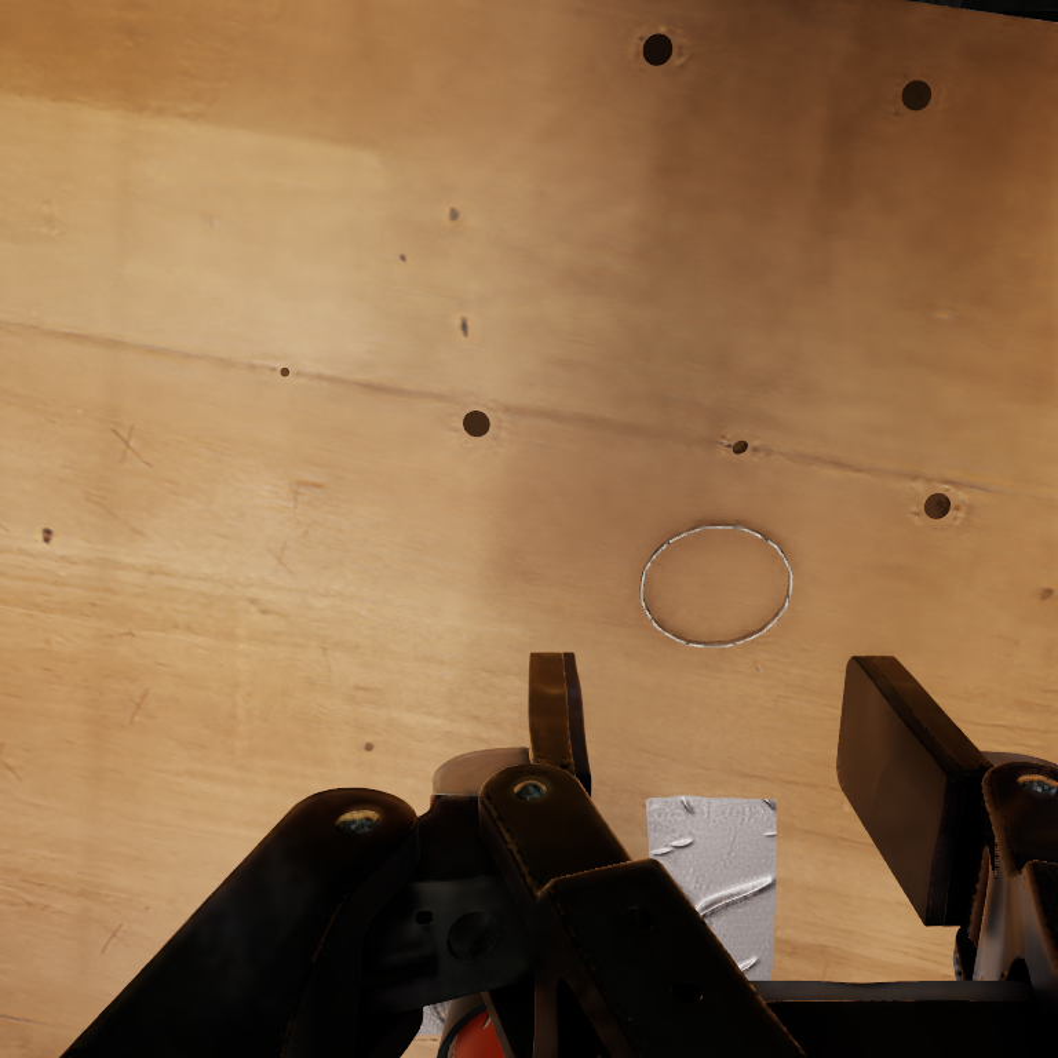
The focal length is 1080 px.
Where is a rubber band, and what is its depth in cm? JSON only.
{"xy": [790, 576], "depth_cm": 37.3}
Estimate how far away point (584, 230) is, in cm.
35.0
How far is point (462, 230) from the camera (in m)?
0.354
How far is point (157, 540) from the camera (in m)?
0.397
